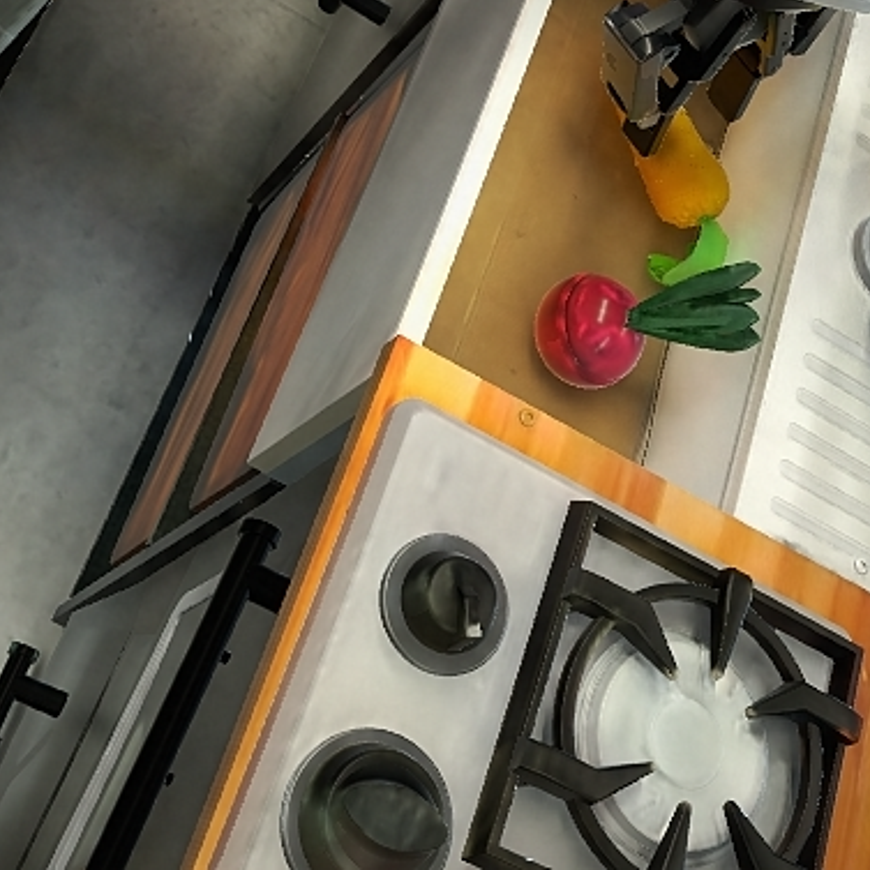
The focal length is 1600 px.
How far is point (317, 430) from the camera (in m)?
0.684
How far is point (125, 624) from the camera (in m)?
0.903
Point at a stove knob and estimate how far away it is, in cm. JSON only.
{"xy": [384, 827], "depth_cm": 50.5}
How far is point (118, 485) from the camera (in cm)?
112.2
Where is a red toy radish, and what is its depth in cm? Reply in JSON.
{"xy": [598, 317], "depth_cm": 71.3}
